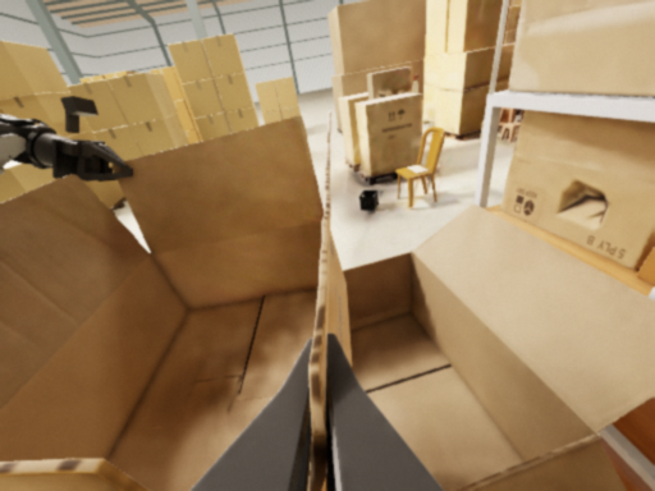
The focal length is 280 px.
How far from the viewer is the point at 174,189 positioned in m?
0.520

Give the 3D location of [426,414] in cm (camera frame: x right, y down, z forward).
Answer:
(24.3, 41.6, 68.5)

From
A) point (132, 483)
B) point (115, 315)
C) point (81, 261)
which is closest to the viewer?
point (132, 483)

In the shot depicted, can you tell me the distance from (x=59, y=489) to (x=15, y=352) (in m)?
0.421

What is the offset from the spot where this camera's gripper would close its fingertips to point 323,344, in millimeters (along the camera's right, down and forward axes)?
(1, -14, -36)

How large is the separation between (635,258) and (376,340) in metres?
0.622

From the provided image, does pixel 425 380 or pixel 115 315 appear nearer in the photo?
pixel 115 315

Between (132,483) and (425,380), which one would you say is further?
(425,380)

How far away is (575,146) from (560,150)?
2.9cm

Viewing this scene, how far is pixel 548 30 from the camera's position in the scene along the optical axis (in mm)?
514

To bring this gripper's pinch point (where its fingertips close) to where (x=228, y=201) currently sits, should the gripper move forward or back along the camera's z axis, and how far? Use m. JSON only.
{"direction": "forward", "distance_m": 0.412}

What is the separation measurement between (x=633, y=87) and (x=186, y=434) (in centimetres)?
84.1

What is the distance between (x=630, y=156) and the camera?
1.563 feet

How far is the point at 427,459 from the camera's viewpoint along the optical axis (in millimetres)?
609

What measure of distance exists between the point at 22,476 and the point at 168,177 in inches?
21.11

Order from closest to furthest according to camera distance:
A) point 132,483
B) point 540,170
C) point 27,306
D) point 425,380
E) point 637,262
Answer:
point 132,483
point 27,306
point 637,262
point 540,170
point 425,380

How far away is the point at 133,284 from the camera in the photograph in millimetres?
512

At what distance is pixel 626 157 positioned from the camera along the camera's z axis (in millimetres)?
482

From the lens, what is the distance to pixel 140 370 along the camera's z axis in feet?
1.618

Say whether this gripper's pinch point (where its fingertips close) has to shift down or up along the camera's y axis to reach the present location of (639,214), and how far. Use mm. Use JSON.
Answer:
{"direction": "up", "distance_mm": 94}

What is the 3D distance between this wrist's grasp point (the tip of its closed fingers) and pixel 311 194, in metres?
0.419

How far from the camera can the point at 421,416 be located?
68.4 cm

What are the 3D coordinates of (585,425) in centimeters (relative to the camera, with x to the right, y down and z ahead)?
(38.0, 26.5, 41.0)

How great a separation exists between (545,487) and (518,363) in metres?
0.185

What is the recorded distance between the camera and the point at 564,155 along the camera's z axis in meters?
0.579

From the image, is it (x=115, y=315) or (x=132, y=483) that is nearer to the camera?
(x=132, y=483)

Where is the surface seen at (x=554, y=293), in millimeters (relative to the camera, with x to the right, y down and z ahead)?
(434, 92, 533)
